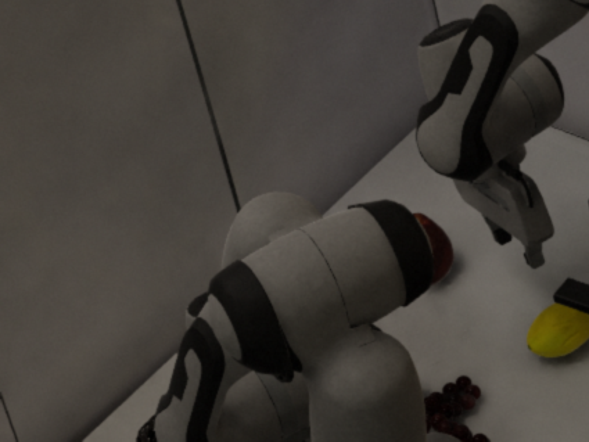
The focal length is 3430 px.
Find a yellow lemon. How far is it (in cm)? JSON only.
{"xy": [559, 322], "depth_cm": 404.5}
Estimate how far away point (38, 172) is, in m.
3.93
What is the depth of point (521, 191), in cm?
388.5
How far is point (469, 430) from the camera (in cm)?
396.5
